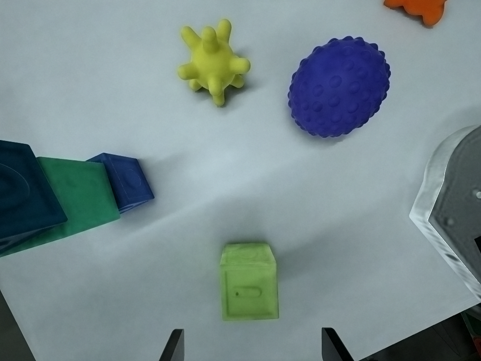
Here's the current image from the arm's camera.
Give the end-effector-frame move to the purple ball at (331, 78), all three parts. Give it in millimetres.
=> 63 to the right, 177 up and 20 forward
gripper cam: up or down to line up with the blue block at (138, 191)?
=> up
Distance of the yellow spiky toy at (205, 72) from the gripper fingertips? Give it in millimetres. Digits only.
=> 213
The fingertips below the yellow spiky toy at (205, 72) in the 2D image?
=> yes
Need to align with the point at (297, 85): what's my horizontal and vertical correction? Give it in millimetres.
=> 44 to the right and 184 up
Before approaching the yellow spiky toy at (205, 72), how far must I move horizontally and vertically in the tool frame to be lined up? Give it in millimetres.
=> 42 to the left and 202 up
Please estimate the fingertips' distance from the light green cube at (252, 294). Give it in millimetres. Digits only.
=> 49
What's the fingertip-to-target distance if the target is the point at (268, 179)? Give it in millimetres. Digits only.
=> 143
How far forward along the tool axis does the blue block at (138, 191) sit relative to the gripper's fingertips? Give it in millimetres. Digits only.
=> 74
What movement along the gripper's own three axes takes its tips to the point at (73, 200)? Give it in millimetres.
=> 125 to the left, 83 up and 7 forward
